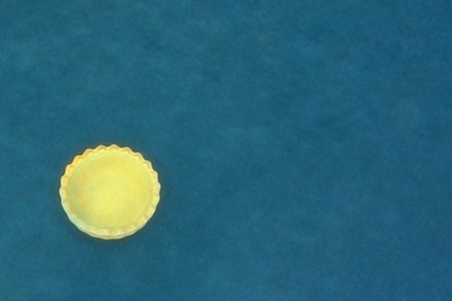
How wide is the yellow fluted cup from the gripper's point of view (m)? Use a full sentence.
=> Measured across, the yellow fluted cup comes to 0.05 meters.
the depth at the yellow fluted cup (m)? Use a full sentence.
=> The distance from the camera to the yellow fluted cup comes out to 0.39 meters.
